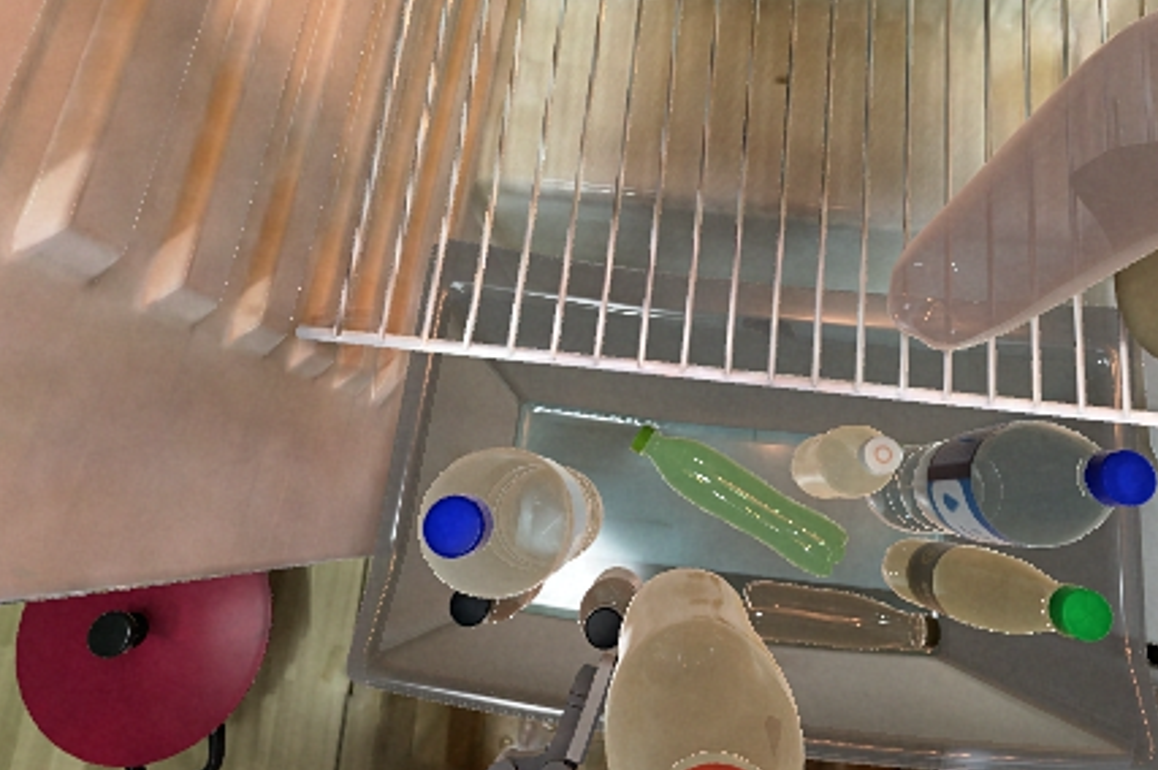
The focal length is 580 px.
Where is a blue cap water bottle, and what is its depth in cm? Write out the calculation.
Position in the image: (972, 483)
Edge pixels: (989, 429), (989, 542)
Size in the image = 542 - 429 = 113 px
Real size ≈ 7.9 cm
Depth = focal length × real size / size in the image = 580 × 7.9 / 113 = 40.5 cm
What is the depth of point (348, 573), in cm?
69.7
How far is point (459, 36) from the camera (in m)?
0.433
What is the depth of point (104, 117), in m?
0.180
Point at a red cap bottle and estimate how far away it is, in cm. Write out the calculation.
Position in the image: (668, 703)
Edge pixels: (604, 713), (788, 688)
Size in the image = √((788 - 604)² + (713 - 688)²) = 186 px
Real size ≈ 6.0 cm
Depth = focal length × real size / size in the image = 580 × 6.0 / 186 = 18.7 cm
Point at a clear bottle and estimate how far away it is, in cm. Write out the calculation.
Position in the image: (790, 605)
Edge pixels: (831, 645), (837, 591)
Size in the image = √((837 - 831)² + (645 - 591)²) = 54 px
Real size ≈ 4.9 cm
Depth = focal length × real size / size in the image = 580 × 4.9 / 54 = 52.6 cm
